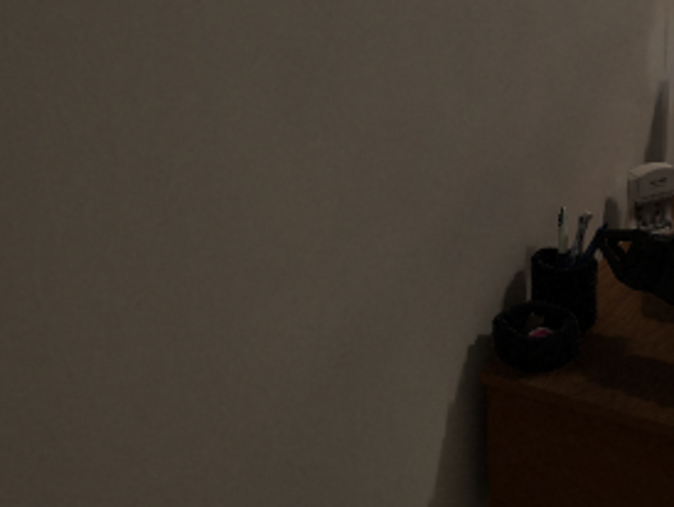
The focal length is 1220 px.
[request] What depth would a depth sensor at the camera report for the tall black container at (584, 294)? [cm] No need to be exact. Say it as you would aloud.
[reply] one hundred fifty-four centimetres
[request] Camera distance of the low black basket at (512, 335)? [cm] No need to be exact. Say it as you would aloud.
[reply] one hundred forty-eight centimetres
[request] Please tell me the depth of pixel (579, 456) as seen from the camera. [cm] No need to be exact. Say it as you would aloud.
[reply] one hundred forty-seven centimetres
